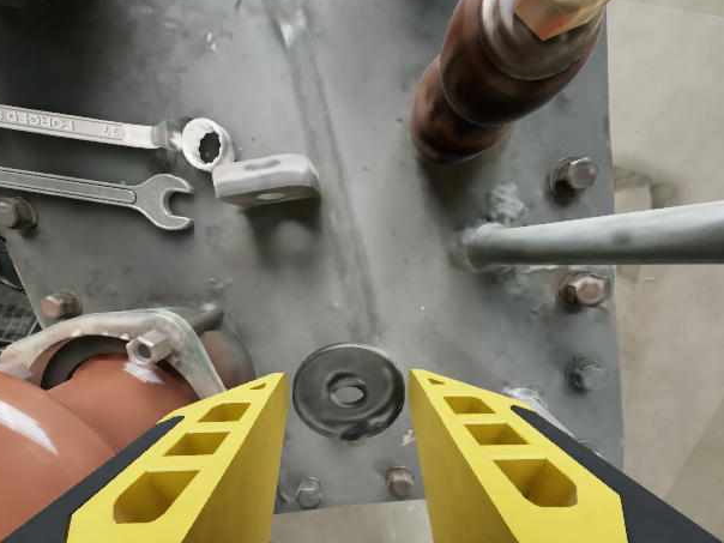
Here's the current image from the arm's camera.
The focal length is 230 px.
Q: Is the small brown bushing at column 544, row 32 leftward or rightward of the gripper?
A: right
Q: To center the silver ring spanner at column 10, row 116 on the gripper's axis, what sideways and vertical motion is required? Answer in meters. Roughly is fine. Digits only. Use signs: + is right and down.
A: -0.21, -0.11
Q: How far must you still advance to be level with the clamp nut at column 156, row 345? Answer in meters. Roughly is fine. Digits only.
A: 0.02
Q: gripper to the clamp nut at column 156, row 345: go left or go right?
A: left
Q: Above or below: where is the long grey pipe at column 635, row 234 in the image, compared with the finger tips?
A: above
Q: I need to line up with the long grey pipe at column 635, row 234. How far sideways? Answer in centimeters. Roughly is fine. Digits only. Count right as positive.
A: +11
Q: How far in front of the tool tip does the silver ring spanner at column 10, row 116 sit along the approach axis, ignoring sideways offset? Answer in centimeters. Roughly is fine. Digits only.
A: 10
